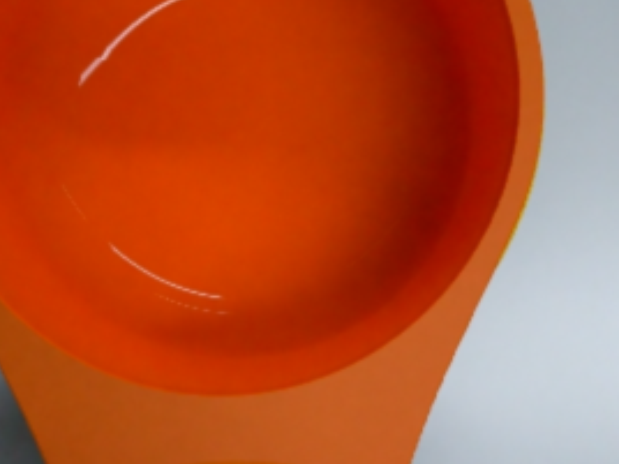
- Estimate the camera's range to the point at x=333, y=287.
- 5.4 inches.
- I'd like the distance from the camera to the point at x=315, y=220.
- 5.5 inches.
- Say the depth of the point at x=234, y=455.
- 4.1 inches.
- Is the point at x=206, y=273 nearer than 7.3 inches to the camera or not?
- Yes.
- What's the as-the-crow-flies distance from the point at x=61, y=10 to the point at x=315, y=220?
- 1.8 inches.
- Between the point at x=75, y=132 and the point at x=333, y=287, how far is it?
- 1.7 inches.
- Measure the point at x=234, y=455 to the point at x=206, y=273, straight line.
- 1.6 inches.
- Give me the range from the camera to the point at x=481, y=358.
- 7.1 inches.
